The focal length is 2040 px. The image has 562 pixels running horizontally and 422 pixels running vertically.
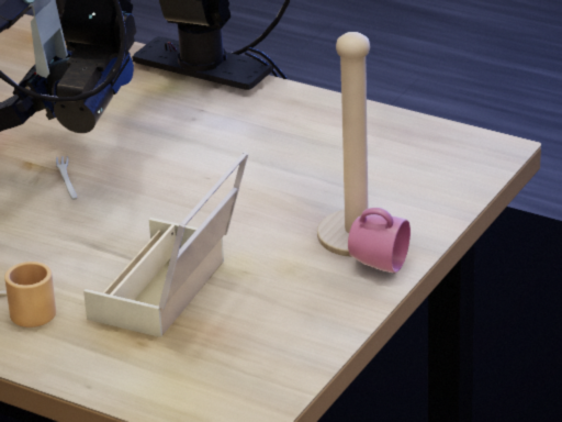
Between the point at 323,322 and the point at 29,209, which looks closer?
the point at 323,322

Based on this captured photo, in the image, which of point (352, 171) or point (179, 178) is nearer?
point (352, 171)

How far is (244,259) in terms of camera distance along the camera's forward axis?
2529mm

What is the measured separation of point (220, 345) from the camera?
238.0 centimetres

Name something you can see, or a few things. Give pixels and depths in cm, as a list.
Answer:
- wooden box [152,306]: 238.0 cm
- brown cup [22,281]: 244.6 cm
- pink cup [373,232]: 246.0 cm
- wooden stand [355,74]: 242.4 cm
- fork [72,197]: 266.0 cm

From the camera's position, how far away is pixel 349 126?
2465 millimetres

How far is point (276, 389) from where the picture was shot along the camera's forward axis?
7.564 feet

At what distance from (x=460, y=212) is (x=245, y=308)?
33.6 centimetres

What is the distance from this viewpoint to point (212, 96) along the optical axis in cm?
288.2

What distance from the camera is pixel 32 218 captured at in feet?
8.63

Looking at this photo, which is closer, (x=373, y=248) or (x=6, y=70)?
(x=373, y=248)

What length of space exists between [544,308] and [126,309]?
170.1 centimetres

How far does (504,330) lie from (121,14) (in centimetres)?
158.0

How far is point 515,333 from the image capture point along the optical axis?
3882 mm

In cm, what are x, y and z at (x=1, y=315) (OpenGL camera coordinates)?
(-33.6, -12.6, -244.7)

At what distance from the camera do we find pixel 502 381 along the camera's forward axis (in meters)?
3.76

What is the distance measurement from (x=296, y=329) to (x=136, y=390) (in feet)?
0.70

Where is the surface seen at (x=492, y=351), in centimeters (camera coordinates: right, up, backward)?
(39.8, -26.4, -383.8)
